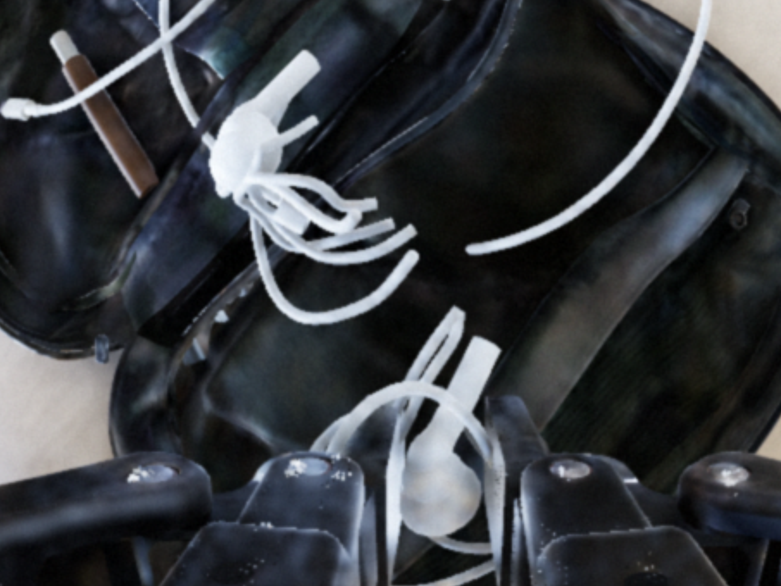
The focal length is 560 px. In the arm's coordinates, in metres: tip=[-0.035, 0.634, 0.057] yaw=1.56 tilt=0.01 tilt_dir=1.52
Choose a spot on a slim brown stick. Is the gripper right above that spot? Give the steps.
Slim brown stick: at (102, 104)
Going straight down, the gripper lands at: (442, 398)
Offset right in the image ≈ -0.113 m
Offset up in the image ≈ 0.085 m
Image right, in the arm's axes = (cos(yaw), sin(yaw)) = (cos(1.56), sin(1.56)) = (0.011, 1.000)
Image up, in the arm's axes = (-sin(yaw), cos(yaw)) = (-1.000, 0.011)
Move = offset right · image right + offset up · image up = -0.113 · (0.011, 1.000) + 0.085 · (-1.000, 0.011) = (-0.086, -0.112) m
New position = tip + move = (-0.035, 0.634) + (-0.086, -0.112) = (-0.121, 0.522) m
Length of the move = √((-0.086)² + (-0.112)²) = 0.141 m
Lined up (within 0.02 m)? 0.141 ≥ 0.02, so no
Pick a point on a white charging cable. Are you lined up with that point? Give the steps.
White charging cable: at (16, 109)
Going straight down, the gripper lands at: (442, 398)
Offset right in the image ≈ -0.153 m
Offset up in the image ≈ 0.086 m
Image right, in the arm's axes = (cos(yaw), sin(yaw)) = (cos(1.56), sin(1.56)) = (0.011, 1.000)
Image up, in the arm's axes = (-sin(yaw), cos(yaw)) = (-1.000, 0.011)
Move = offset right · image right + offset up · image up = -0.153 · (0.011, 1.000) + 0.086 · (-1.000, 0.011) = (-0.088, -0.152) m
New position = tip + move = (-0.035, 0.634) + (-0.088, -0.152) = (-0.123, 0.482) m
Length of the move = √((-0.088)² + (-0.152)²) = 0.176 m
Lined up (within 0.02 m)? 0.176 ≥ 0.02, so no
